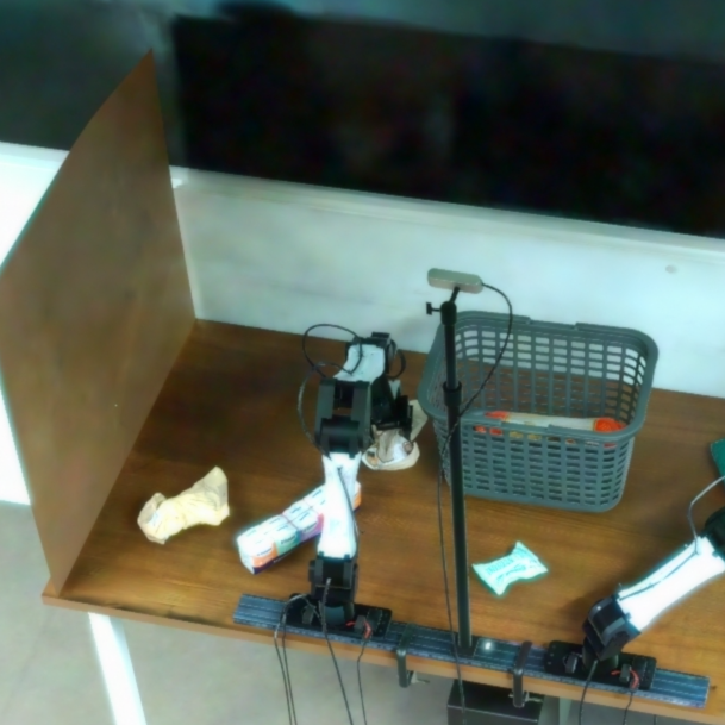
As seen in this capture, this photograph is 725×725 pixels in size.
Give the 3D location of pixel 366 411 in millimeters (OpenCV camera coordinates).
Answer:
(6, 88, 3671)

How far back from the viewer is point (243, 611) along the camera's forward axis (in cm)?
386.2

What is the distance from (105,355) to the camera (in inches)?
158.13

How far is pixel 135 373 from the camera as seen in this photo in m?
4.19

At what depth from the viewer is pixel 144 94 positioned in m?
4.01

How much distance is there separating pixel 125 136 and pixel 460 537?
105.4 centimetres

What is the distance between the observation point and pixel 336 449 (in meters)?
3.69

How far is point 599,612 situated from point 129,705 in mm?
1149

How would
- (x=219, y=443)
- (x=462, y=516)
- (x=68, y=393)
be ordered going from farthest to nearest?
(x=219, y=443) > (x=68, y=393) > (x=462, y=516)

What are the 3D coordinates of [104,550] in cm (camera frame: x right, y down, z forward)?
(-50.8, 37.0, 402.4)

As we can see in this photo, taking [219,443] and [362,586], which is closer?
[362,586]

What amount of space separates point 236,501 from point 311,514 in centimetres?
20.2

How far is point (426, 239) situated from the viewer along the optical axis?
13.612 ft

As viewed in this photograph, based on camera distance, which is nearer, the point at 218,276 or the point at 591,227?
the point at 591,227

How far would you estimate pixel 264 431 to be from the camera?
423.3 centimetres

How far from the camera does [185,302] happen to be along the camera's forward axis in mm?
4419

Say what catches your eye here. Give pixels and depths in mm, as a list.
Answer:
- beige crumpled bag [214, 501]: 4051 mm
- dark grey plastic basket [562, 469]: 3893 mm

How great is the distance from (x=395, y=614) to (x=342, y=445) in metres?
0.38
